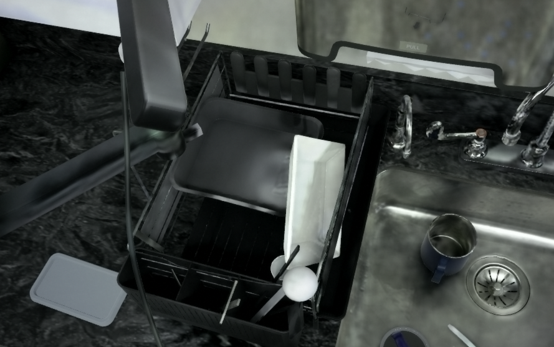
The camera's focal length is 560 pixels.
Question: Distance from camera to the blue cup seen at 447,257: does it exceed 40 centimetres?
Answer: yes

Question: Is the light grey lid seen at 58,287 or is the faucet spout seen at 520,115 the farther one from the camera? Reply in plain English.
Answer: Measured from the camera, the farther of the light grey lid seen at 58,287 and the faucet spout seen at 520,115 is the light grey lid.

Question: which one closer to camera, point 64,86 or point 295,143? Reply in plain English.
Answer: Looking at point 64,86 and point 295,143, the camera sits closer to point 295,143.

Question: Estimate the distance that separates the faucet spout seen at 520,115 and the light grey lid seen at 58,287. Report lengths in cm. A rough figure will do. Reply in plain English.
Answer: Straight-line distance, the faucet spout seen at 520,115 to the light grey lid seen at 58,287: 78 centimetres.

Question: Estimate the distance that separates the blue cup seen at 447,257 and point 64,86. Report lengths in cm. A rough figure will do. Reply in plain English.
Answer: Measured point to point, the blue cup seen at 447,257 and point 64,86 are 86 centimetres apart.

